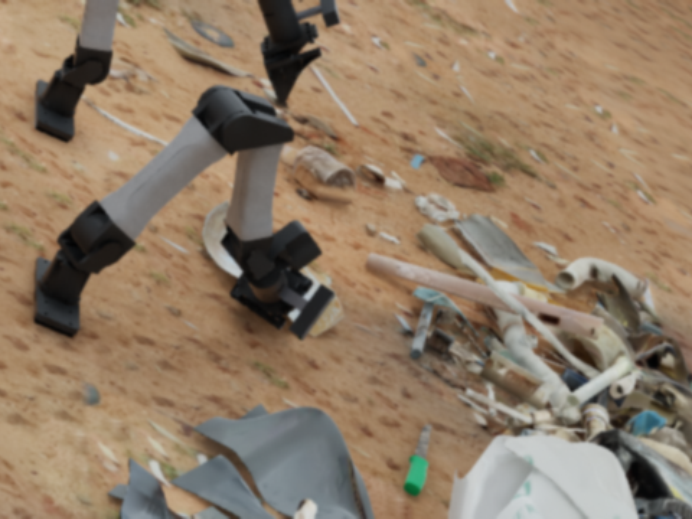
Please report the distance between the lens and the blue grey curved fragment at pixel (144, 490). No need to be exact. 3.5 metres
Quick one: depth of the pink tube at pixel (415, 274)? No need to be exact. 4.8 metres
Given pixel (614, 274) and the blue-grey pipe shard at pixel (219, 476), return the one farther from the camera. pixel (614, 274)
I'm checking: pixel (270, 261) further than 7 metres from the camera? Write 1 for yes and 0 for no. 0
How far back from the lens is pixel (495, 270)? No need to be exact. 5.0 metres
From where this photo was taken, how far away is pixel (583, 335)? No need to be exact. 4.8 metres
